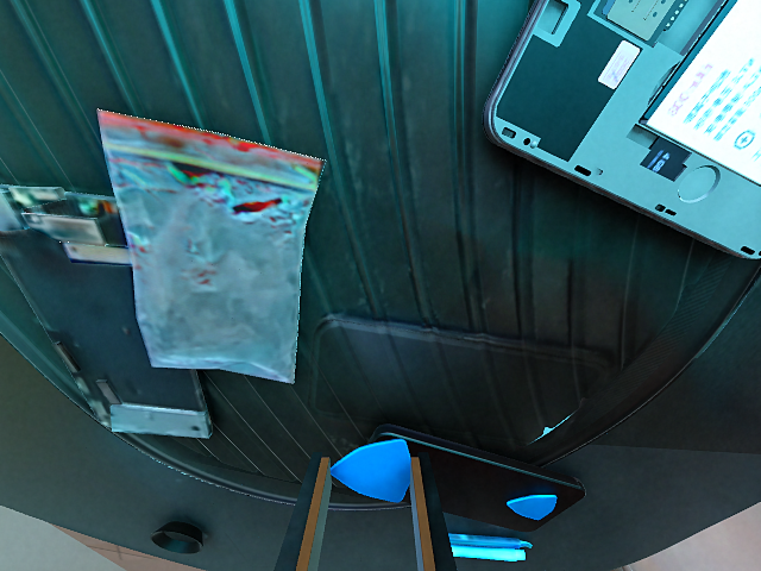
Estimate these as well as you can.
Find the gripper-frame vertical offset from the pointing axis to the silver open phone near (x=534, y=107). The up/down offset of the silver open phone near (x=534, y=107) from the tool axis, in gripper coordinates, is 0.124m up.
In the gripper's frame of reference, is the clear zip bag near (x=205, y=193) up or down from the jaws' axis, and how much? For the arm to point straight at the clear zip bag near (x=205, y=193), its up/down shift in the gripper's own frame is 0.102m up.
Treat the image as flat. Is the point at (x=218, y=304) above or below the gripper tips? In the image, the point at (x=218, y=304) is above the gripper tips.
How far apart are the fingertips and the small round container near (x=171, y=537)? Measured from the fingertips, the small round container near (x=171, y=537) is 0.270m away.
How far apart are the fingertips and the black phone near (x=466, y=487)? Measured from the fingertips, the black phone near (x=466, y=487) is 0.105m away.
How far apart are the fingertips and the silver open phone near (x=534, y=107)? Measured from the fingertips, the silver open phone near (x=534, y=107) is 0.133m away.
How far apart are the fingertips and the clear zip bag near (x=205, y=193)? Measured from the fingertips, the clear zip bag near (x=205, y=193) is 0.119m away.
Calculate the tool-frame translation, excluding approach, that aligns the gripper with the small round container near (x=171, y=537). In the end effector's frame, pointing the fingers straight at the small round container near (x=171, y=537) calls for a shift of 0.179m left and 0.183m down.
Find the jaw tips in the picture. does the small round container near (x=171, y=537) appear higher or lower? In the picture, the small round container near (x=171, y=537) appears lower than the jaw tips.
